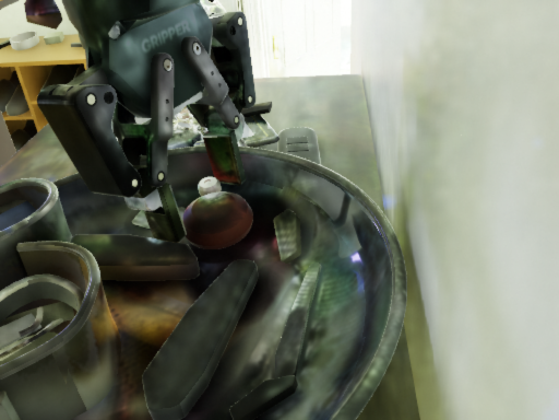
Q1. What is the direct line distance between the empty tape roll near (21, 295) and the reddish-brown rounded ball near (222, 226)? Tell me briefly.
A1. roughly 11.6 centimeters

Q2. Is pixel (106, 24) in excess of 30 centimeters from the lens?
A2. no

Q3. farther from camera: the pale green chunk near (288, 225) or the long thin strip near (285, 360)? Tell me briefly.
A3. The pale green chunk is further.

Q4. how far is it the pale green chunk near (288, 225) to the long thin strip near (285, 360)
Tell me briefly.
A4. About 9.6 centimeters.

